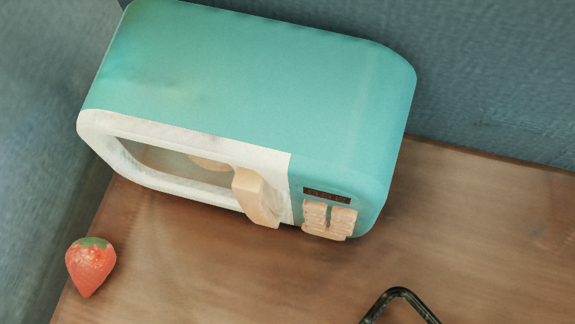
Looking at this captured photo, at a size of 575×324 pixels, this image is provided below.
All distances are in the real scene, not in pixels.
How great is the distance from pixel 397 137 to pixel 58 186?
0.315 metres

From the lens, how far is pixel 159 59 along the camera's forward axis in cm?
34.8

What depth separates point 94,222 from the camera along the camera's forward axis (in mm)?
471

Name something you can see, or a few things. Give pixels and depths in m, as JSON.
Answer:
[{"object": "teal toy microwave", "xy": [221, 124], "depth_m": 0.330}, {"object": "red strawberry", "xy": [87, 262], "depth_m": 0.419}]

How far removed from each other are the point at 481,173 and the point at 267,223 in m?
0.202

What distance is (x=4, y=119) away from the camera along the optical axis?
42.4cm

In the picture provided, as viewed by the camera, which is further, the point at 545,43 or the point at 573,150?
the point at 573,150

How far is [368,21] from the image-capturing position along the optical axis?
353 mm

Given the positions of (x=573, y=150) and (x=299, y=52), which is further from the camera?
(x=573, y=150)

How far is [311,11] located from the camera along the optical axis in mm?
361

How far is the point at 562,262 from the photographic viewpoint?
0.436 m

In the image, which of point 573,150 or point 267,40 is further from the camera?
point 573,150

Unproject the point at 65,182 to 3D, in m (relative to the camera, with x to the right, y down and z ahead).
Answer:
(-0.206, 0.019, 0.488)

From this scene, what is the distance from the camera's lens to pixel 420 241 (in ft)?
1.472

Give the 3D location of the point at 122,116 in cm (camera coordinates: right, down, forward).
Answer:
(-10.5, -2.9, 33.5)

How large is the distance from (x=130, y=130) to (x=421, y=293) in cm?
26.6

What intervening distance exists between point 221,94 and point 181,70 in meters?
0.033

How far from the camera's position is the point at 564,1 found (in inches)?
11.29
